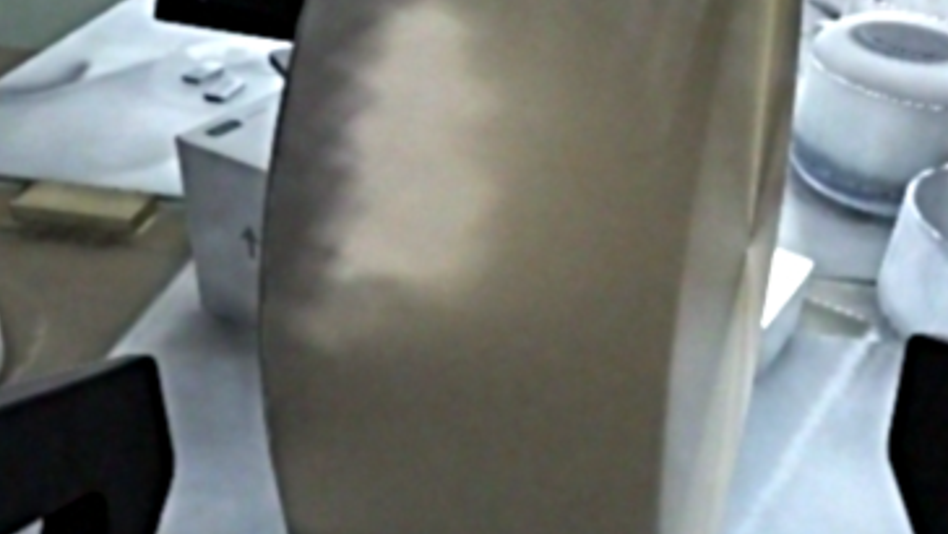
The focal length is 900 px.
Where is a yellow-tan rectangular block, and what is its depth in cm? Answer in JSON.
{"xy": [97, 217], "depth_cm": 54.2}
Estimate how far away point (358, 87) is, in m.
0.081
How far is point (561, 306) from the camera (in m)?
0.081
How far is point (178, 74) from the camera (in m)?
0.746
